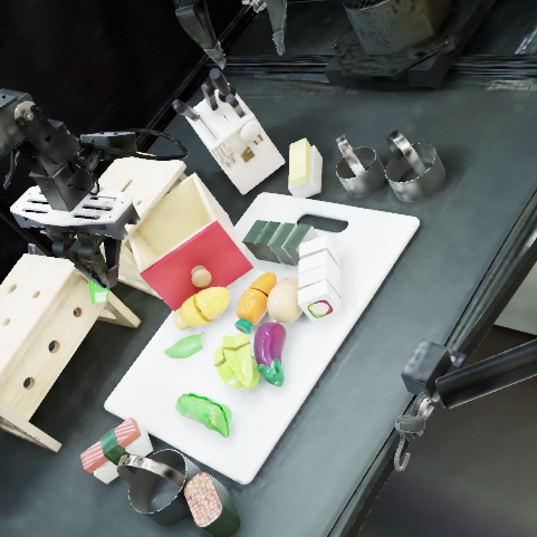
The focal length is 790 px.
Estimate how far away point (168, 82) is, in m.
1.358
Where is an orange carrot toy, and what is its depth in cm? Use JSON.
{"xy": [253, 303], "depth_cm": 91.7}
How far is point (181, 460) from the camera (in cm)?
87.4
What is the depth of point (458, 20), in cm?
101.8
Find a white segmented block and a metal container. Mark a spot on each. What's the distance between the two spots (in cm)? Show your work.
White segmented block: pixel (315, 299), depth ≈ 86.2 cm
Metal container: pixel (142, 482), depth ≈ 87.0 cm
Offset across the image ≈ 27.6 cm
Depth offset = 87.0 − 86.2 = 0.8 cm
Total distance = √(offset across the image² + depth offset²) = √(27.6² + 0.8²) = 27.6 cm
